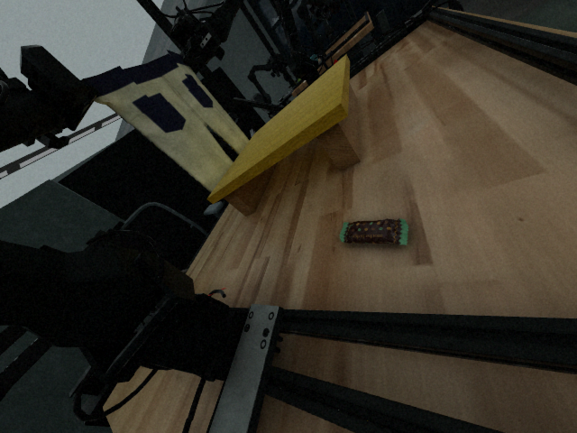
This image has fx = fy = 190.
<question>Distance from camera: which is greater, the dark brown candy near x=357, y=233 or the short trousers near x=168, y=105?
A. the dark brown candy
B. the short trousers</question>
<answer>B</answer>
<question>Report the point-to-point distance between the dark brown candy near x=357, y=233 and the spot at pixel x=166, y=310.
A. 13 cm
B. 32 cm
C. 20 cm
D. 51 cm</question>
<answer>C</answer>
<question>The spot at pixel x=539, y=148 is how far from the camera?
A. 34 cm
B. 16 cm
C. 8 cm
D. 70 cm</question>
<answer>B</answer>
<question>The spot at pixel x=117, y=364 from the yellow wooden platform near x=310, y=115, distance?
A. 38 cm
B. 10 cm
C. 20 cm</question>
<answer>A</answer>
